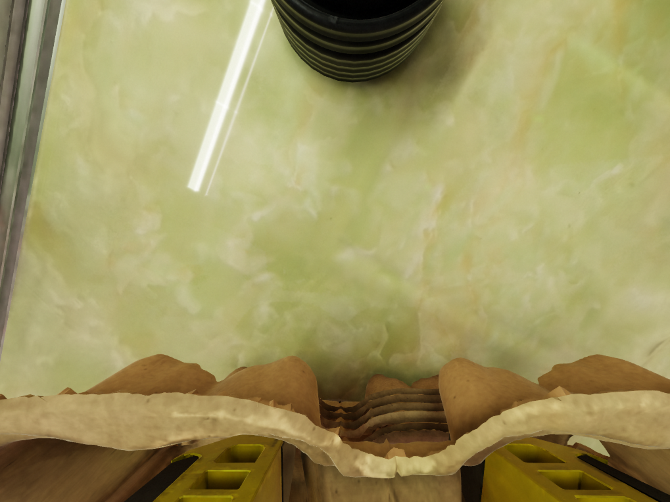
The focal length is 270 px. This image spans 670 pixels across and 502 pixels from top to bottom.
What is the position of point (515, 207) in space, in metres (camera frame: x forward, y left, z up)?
(0.176, -0.120, 0.029)

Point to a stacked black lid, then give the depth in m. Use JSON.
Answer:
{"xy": [356, 69], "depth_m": 0.141}

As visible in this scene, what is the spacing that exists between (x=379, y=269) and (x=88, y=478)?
0.16m

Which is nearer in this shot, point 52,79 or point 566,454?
point 566,454

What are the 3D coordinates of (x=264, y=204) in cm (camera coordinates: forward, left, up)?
(18.0, 4.8, 3.1)

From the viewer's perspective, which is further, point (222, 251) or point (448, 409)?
point (222, 251)

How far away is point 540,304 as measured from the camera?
194 millimetres

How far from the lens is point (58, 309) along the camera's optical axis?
0.20 meters

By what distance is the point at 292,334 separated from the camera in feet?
0.68

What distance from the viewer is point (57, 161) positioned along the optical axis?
175mm

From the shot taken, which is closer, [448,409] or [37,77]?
[448,409]

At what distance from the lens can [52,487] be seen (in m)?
0.07

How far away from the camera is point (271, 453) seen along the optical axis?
0.07 m

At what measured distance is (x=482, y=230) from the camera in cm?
18.1

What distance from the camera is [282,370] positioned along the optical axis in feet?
0.27

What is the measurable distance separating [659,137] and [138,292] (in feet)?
1.19

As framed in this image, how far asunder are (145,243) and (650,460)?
265 mm

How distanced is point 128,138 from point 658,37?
318 millimetres
